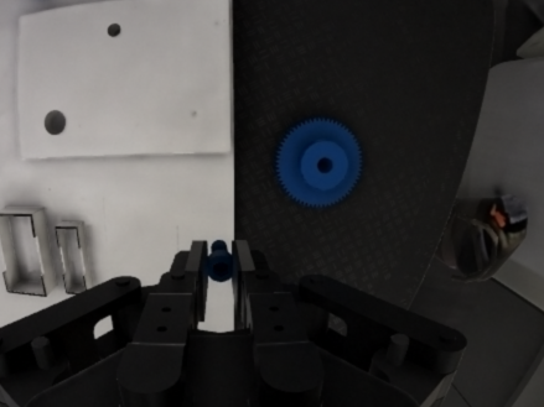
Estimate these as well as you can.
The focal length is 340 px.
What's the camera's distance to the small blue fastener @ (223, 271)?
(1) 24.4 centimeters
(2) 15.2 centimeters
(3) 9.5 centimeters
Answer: 2
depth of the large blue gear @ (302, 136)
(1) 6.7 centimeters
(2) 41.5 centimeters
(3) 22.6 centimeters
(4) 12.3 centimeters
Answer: 3
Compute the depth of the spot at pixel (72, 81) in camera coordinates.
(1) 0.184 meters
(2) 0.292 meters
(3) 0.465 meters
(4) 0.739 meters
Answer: 1
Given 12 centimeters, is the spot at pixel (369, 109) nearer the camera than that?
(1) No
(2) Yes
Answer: 1
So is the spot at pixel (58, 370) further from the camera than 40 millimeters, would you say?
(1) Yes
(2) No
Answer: 1
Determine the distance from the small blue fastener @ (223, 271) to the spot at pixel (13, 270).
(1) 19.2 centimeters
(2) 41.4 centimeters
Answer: 1
